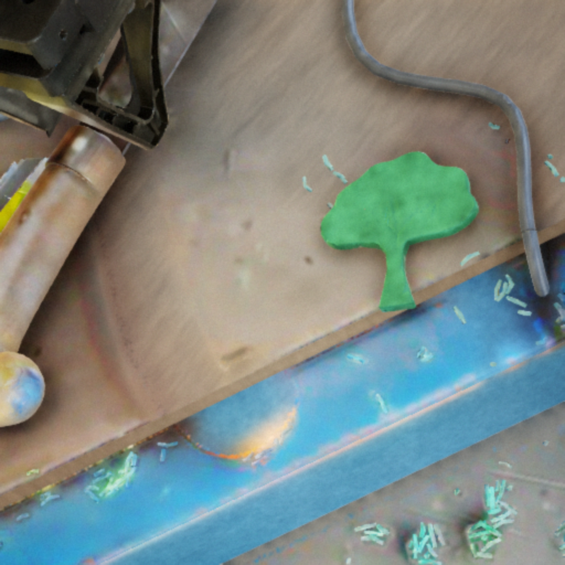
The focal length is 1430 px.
camera to the dark grey cord at (461, 88) distance pls
(1) 726 millimetres
(2) 497 millimetres
Answer: (2)
Looking at this photo, what's the depth of the point at (270, 308)?
(1) 918 millimetres
(2) 254 millimetres
(3) 483 millimetres
(4) 134 millimetres
Answer: (3)
What depth would a depth sensor at the camera report for the point at (114, 126)?
(1) 741 millimetres
(2) 483 millimetres
(3) 1137 millimetres
Answer: (2)
Estimate the distance between the camera and the point at (552, 558).
(1) 459 millimetres
(2) 1401 millimetres
(3) 802 millimetres
Answer: (1)
How far back from the lens is the point at (450, 100)?
(1) 502 millimetres
(2) 319 millimetres
Answer: (1)
Does the gap between the lens and the point at (403, 534) exceed 870 millimetres?
(1) Yes
(2) No
Answer: (2)
Can you tell how far the point at (446, 180) is from the camera?
(1) 91 millimetres
(2) 158 millimetres
(3) 276 millimetres
(4) 481 millimetres
Answer: (4)
Need depth of the point at (484, 317) from the camera.
(1) 144 millimetres
(2) 464 millimetres
(3) 80 millimetres
(4) 258 millimetres
Answer: (2)
